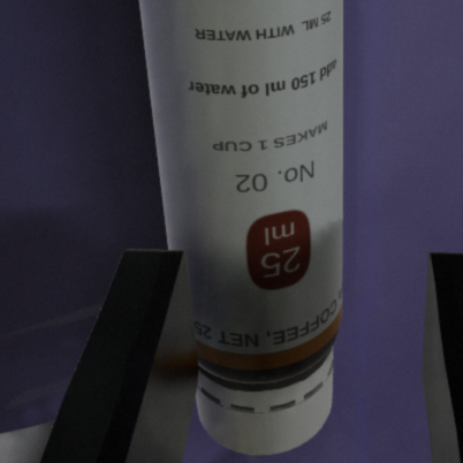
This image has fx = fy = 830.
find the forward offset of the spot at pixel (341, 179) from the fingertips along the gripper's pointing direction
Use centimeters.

1.2cm

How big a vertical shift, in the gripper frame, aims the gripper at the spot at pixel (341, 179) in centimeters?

Up 1.2cm

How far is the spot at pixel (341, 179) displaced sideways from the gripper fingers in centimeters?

Right 0.4cm

